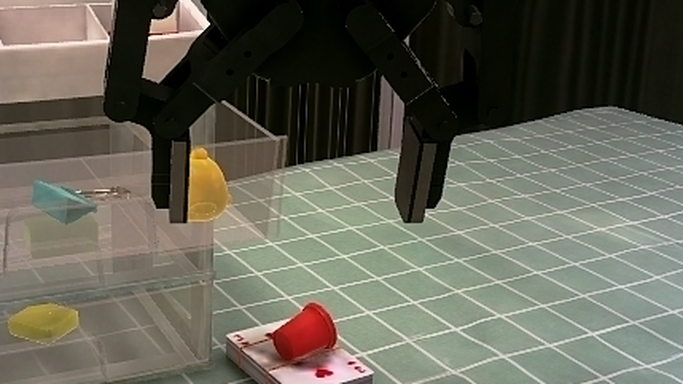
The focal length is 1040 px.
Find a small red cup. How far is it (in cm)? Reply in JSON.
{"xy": [317, 321], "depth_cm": 62.5}
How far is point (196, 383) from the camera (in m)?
0.623
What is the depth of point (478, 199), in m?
0.941
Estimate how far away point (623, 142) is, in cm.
112.2
